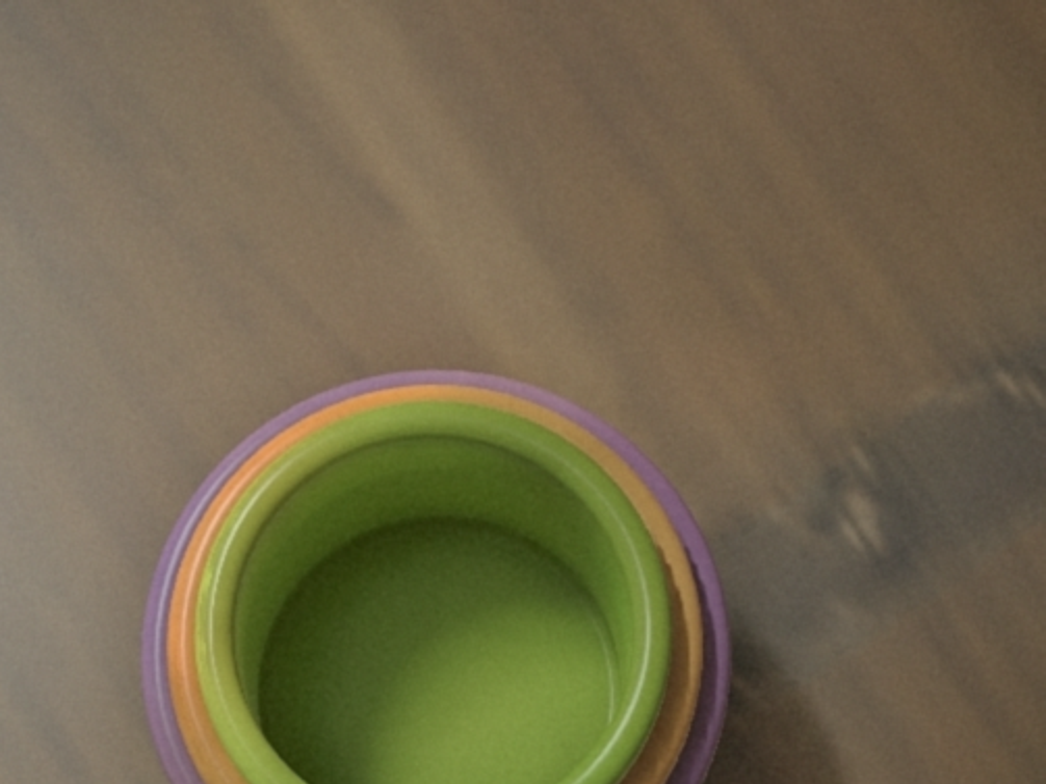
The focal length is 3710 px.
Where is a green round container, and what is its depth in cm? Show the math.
Position in the image: (421, 543)
Opposite edges: (193, 635), (671, 635)
Apparent size = 671 − 193 = 478 px
Physical size ≈ 5.0 cm
Distance = focal length × physical size / apparent size = 3710 × 5.0 / 478 = 38.8 cm
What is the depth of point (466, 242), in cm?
44.7
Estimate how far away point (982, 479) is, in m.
0.437
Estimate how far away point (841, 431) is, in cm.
43.9
